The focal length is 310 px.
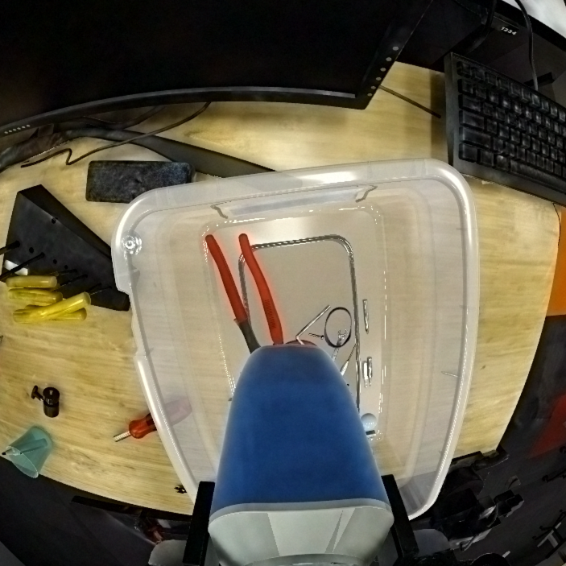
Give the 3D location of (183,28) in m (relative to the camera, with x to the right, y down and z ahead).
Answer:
(-0.059, -0.152, 0.131)

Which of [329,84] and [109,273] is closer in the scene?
[329,84]

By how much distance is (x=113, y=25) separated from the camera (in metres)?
0.115

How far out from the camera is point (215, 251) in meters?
0.317

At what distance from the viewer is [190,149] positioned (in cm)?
29.3

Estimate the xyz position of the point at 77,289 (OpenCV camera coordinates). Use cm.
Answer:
(-25.1, 0.9, 31.4)

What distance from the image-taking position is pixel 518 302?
362 millimetres

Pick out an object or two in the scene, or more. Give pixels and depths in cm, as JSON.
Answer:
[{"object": "keyboard", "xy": [531, 130], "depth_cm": 24.1}]

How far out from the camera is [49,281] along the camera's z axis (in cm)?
22.7

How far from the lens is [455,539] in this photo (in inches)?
12.24

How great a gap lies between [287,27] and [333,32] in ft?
0.092

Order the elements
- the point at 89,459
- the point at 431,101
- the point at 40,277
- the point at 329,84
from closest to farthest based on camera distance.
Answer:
the point at 329,84, the point at 40,277, the point at 431,101, the point at 89,459

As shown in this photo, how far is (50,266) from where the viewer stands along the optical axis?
29.8 cm

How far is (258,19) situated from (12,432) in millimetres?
788

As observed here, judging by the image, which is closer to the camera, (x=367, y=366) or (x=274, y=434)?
(x=274, y=434)

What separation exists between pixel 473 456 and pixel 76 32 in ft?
2.458

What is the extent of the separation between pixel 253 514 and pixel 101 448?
0.512 metres

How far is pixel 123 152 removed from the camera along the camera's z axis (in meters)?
0.301
